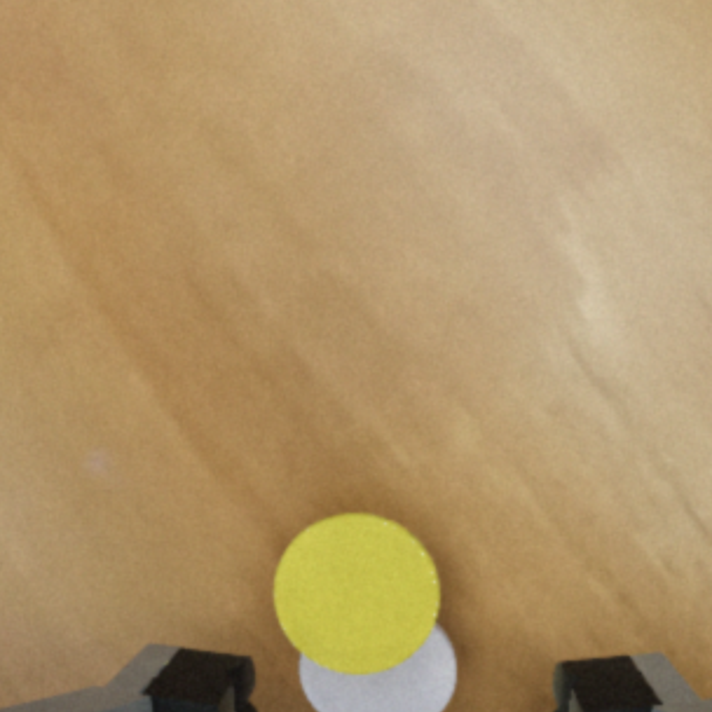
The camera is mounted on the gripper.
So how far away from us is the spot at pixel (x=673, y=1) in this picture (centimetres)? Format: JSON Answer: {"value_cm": 11.1}
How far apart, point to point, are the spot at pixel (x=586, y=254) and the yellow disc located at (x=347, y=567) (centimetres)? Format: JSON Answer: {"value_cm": 7.0}
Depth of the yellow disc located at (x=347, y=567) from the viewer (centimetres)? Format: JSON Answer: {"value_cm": 11.3}
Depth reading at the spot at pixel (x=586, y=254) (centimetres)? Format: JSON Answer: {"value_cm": 11.4}
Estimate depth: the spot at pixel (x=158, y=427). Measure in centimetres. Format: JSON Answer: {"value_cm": 12.2}
